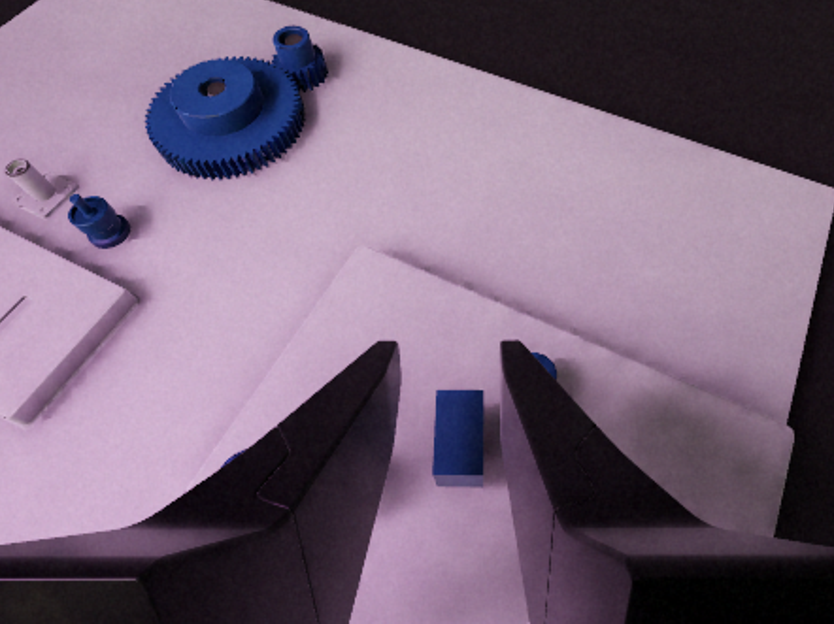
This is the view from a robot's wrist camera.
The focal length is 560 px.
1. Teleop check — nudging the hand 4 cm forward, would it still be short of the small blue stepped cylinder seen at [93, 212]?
yes
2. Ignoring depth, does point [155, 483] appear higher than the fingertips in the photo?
No.
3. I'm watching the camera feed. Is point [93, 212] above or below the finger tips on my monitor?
In the photo, point [93, 212] is above the finger tips.
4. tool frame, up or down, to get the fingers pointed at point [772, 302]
For pointing at point [772, 302], the required vertical shift in gripper coordinates is down.
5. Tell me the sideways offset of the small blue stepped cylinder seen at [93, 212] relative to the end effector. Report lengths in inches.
For the small blue stepped cylinder seen at [93, 212]: 5.2 in to the left.
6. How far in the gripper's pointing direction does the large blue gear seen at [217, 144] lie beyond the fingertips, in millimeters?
127 mm or so.
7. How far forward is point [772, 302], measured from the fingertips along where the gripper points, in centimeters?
I'd say 7.7 cm.
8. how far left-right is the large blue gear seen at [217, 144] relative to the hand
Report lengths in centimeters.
Roughly 9.9 cm to the left.
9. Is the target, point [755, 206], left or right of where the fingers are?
Right, as far as I can tell.
